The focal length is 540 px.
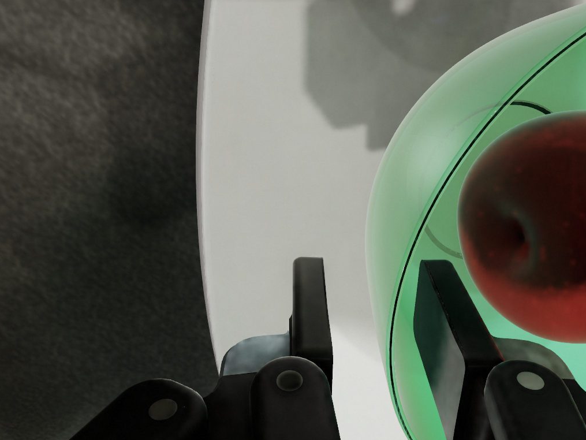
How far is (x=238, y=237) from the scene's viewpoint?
19.6 centimetres

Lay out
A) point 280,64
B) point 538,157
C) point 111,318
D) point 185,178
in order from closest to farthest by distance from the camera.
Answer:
point 538,157
point 280,64
point 185,178
point 111,318

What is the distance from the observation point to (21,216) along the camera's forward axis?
0.92 meters

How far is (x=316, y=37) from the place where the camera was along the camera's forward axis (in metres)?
0.17

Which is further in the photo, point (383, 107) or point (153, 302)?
point (153, 302)

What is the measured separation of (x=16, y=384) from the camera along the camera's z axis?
1.05 metres

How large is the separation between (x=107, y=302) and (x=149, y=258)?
0.12 m

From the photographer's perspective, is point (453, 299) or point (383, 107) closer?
point (453, 299)

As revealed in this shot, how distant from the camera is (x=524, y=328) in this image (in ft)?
0.56

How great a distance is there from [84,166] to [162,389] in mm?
899

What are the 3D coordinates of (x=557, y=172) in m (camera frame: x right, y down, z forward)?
(0.073, -0.013, 0.149)

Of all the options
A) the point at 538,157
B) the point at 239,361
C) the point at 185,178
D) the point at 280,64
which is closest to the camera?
the point at 239,361

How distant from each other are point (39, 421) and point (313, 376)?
3.965 feet

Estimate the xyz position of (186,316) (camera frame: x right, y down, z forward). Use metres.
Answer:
(-0.214, 0.193, 1.074)

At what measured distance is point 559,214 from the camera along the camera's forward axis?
147 millimetres

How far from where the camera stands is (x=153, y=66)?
2.841 ft

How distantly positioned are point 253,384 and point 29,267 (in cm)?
99.4

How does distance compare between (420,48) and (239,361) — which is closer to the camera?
(239,361)

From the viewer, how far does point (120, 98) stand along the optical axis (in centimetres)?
87.5

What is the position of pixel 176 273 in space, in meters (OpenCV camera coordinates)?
(-0.224, 0.104, 1.030)

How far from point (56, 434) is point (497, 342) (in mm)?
1231

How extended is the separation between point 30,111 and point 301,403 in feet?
2.96

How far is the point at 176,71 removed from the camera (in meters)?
0.88
